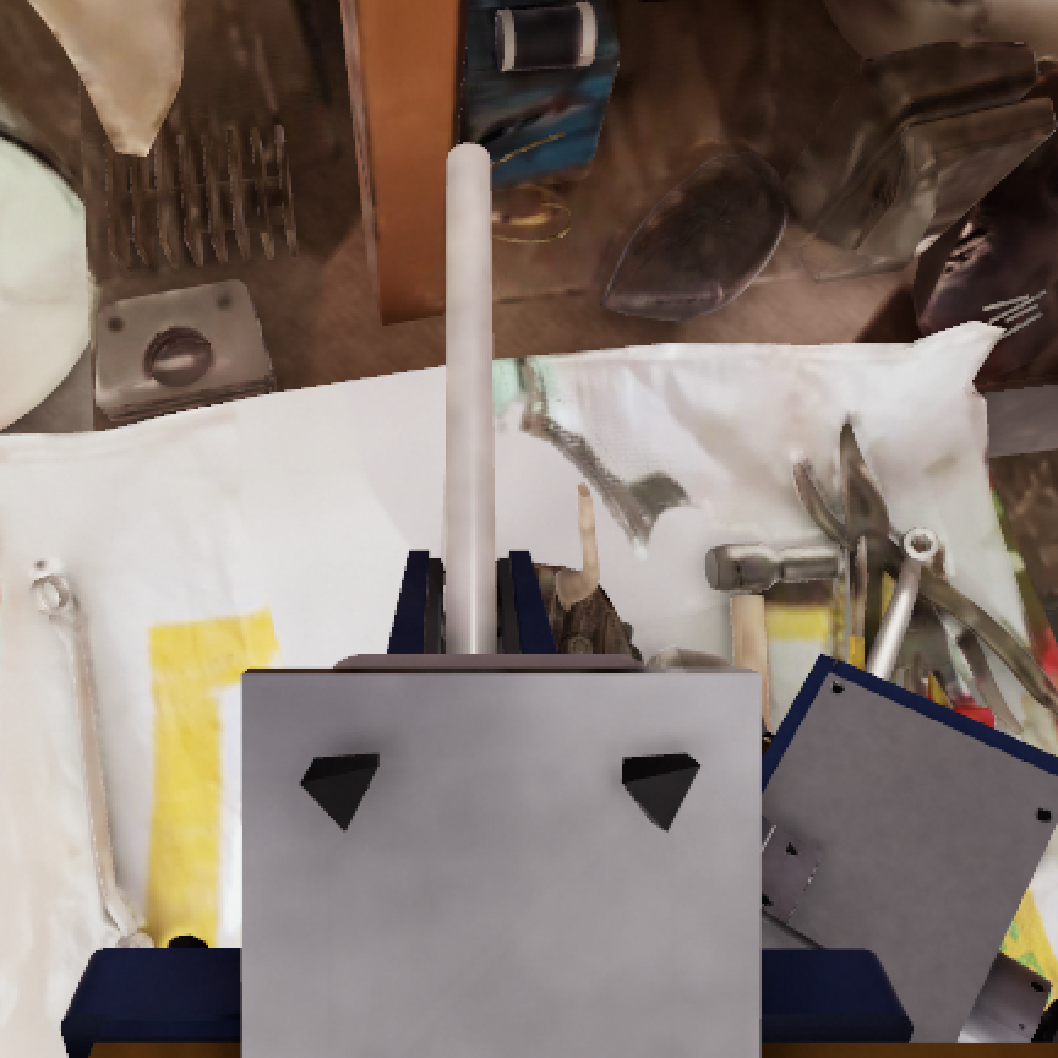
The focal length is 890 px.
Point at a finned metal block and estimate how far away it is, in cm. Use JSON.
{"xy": [177, 211], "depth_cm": 69.7}
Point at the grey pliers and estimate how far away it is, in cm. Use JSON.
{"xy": [873, 527], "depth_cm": 56.6}
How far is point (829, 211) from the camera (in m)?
0.681
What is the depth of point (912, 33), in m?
0.715
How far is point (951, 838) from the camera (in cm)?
27.6
